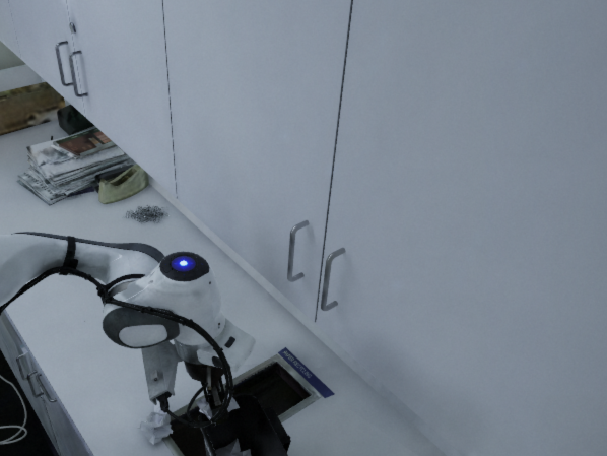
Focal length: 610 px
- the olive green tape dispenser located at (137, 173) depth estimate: 1.98 meters
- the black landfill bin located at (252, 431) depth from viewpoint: 1.24 meters
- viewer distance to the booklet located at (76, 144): 2.02 meters
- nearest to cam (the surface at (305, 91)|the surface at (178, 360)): the surface at (305, 91)
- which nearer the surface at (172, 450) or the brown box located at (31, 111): the surface at (172, 450)
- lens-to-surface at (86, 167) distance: 1.97 meters
